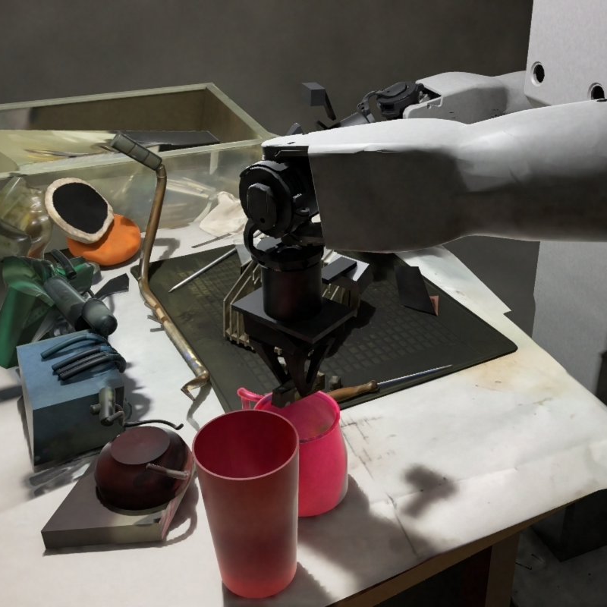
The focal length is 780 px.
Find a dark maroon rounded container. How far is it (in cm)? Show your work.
Pixel: (146, 476)
Opposite edges: (93, 545), (177, 433)
Size in the image = √((177 − 93)² + (545 − 433)²) = 140 px
Real size ≈ 14.4 cm
Distance = focal length × real size / size in the image = 780 × 14.4 / 140 = 80.2 cm
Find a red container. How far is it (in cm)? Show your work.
Pixel: (237, 470)
Opposite edges: (245, 409), (245, 597)
Size in the image = 597 − 409 = 188 px
Real size ≈ 17.8 cm
Distance = focal length × real size / size in the image = 780 × 17.8 / 188 = 73.9 cm
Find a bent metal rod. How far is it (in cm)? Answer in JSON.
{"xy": [121, 146], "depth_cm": 124.0}
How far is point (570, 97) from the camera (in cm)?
99.2
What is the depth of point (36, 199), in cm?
130.7
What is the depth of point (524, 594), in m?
1.34
